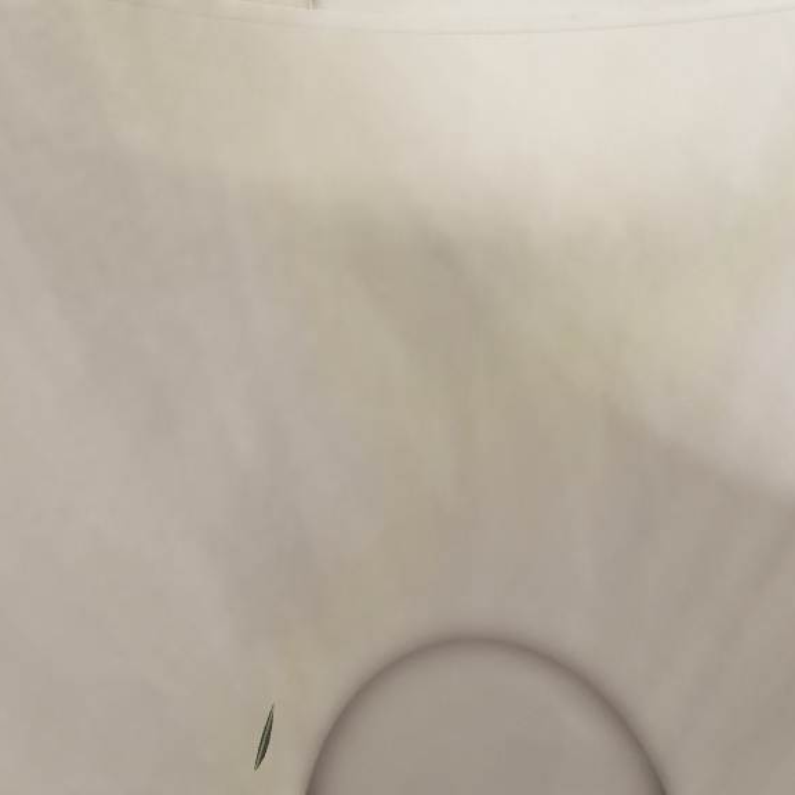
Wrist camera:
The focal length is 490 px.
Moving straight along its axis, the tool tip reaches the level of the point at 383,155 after 6 millimetres.
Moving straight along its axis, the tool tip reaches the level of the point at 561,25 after 8 millimetres.
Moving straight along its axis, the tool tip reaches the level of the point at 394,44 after 7 millimetres.
